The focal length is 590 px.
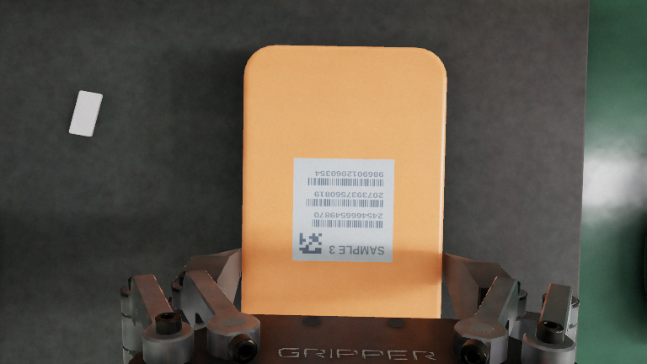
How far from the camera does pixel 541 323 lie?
11.9 cm

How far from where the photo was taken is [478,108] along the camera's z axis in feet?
0.855

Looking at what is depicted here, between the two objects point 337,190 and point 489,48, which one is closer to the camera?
point 337,190

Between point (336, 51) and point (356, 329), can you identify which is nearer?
point (356, 329)

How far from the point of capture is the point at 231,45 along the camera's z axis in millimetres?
260

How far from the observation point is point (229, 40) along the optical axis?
0.852 ft

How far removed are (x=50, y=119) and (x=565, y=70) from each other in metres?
0.229

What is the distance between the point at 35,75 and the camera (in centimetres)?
26.1

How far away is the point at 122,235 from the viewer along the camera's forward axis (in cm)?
26.4

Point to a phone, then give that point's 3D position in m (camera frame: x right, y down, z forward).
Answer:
(316, 115), at (-0.003, -0.025, 0.222)

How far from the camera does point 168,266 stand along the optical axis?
0.868 ft

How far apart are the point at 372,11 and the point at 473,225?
0.105 metres

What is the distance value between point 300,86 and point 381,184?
0.048 metres

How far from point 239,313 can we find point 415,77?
0.127 m

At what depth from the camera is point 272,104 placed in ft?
0.728

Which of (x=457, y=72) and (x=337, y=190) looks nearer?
(x=337, y=190)

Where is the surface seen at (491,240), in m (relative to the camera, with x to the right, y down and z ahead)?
(0.075, 0.026, 0.263)

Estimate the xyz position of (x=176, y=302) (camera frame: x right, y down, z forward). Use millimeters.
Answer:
(-40, 33, 162)
